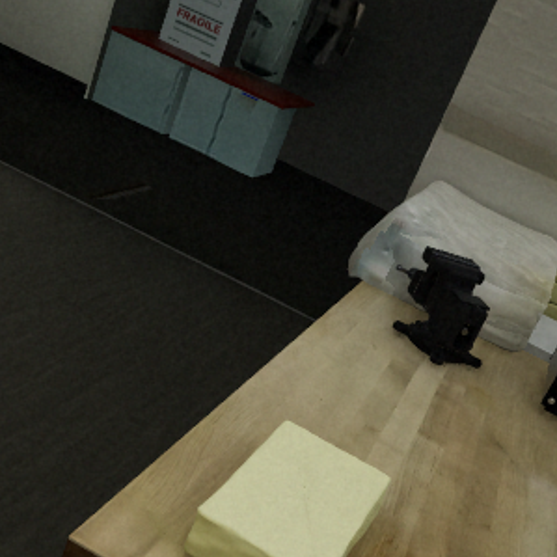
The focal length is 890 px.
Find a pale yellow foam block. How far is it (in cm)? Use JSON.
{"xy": [298, 546], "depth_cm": 80.7}
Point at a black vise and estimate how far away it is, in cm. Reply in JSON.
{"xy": [461, 317], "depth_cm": 149.0}
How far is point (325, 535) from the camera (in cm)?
83.8
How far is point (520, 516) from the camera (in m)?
1.147
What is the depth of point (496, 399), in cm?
149.0
